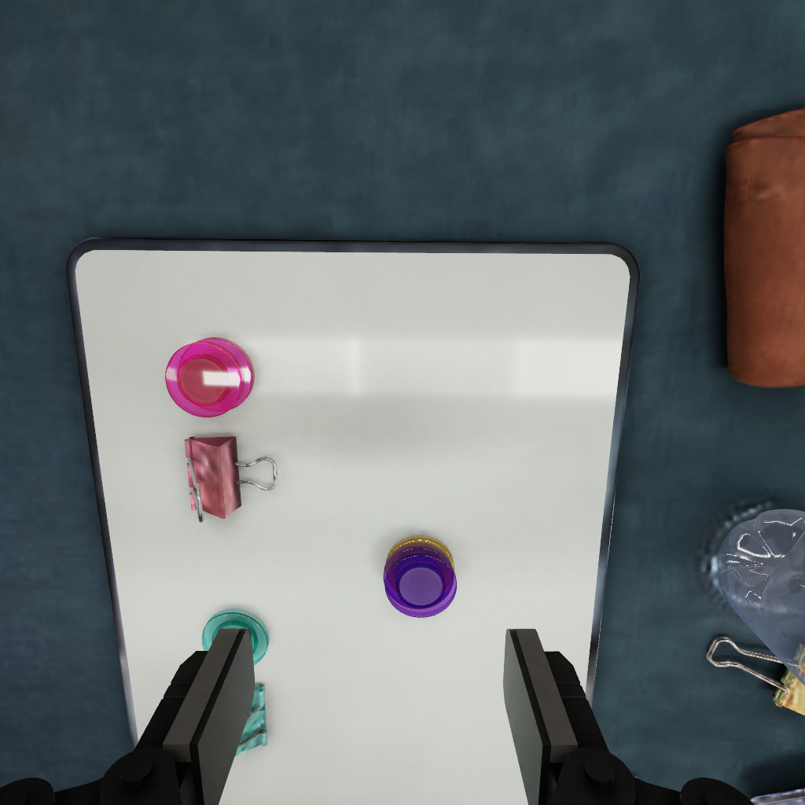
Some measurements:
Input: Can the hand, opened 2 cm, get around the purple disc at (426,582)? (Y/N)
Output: N
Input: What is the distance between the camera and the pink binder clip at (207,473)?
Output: I'd estimate 24 cm.
